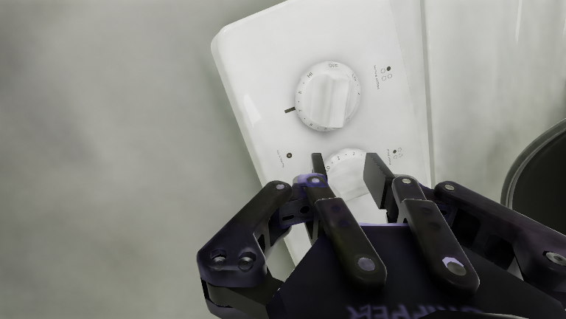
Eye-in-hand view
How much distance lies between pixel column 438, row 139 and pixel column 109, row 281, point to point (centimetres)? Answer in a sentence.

Pixel column 109, row 281 lies at a distance from pixel column 438, row 139 of about 39.8 centimetres.

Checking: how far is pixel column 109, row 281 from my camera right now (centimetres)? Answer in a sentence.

Seen from the camera, pixel column 109, row 281 lies at a depth of 27.7 centimetres.

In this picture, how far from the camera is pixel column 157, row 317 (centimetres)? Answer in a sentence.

Pixel column 157, row 317 appears at a camera distance of 31.5 centimetres.

